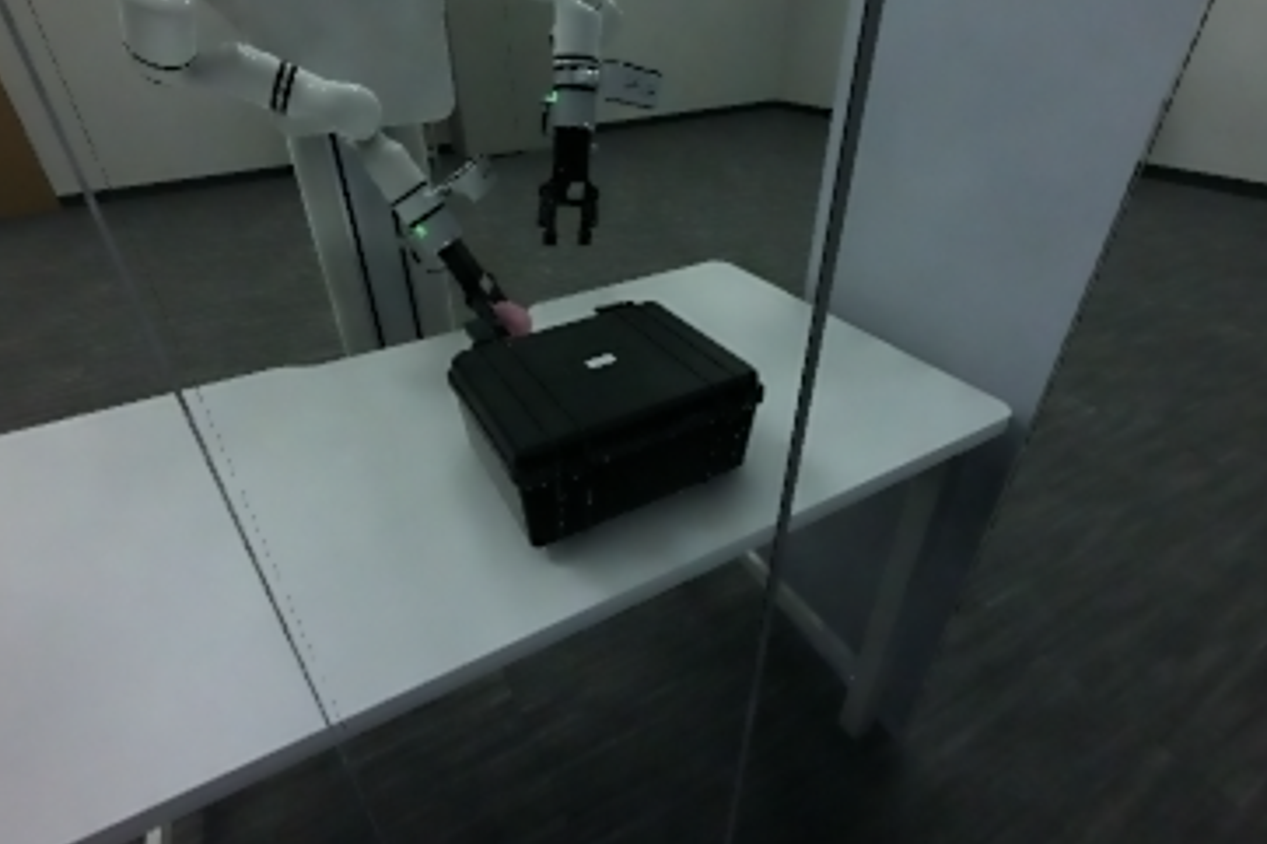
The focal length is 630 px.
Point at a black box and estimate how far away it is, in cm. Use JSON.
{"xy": [586, 443], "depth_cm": 54.6}
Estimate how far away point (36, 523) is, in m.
0.66
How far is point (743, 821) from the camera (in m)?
1.06
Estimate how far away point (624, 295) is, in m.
1.09
